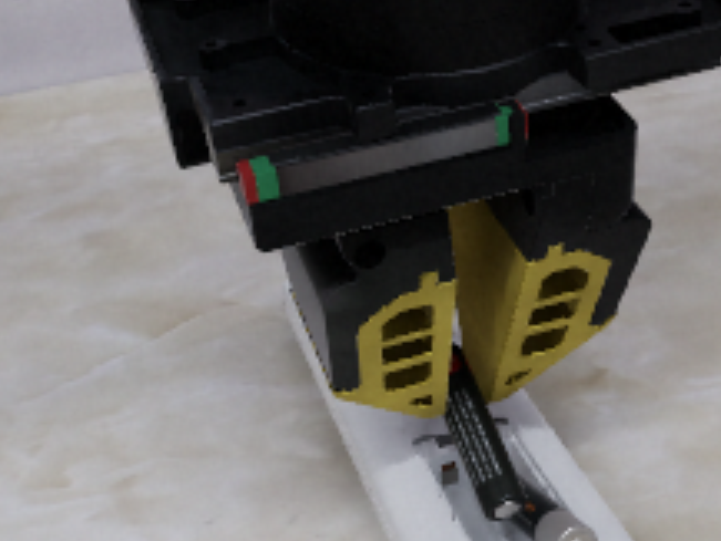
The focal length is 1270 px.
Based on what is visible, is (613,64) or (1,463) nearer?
(613,64)

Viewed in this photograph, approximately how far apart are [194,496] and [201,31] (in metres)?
0.142

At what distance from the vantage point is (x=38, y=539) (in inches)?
12.88

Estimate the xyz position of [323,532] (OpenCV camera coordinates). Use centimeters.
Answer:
(-0.9, 6.6, 31.6)

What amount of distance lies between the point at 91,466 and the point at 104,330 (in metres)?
0.074

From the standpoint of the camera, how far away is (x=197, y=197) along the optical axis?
0.500 metres

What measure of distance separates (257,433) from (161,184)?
184 mm

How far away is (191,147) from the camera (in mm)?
228

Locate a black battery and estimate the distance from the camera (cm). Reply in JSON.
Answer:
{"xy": [466, 413], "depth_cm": 28.1}

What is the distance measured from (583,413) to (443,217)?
0.139 metres

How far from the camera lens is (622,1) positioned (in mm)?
234

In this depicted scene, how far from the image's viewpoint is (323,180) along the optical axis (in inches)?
8.22

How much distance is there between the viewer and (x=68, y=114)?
1.955 feet

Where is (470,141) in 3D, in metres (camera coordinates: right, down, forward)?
(0.018, -0.021, 0.212)

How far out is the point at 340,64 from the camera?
21.4cm

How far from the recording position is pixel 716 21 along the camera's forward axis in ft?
0.735
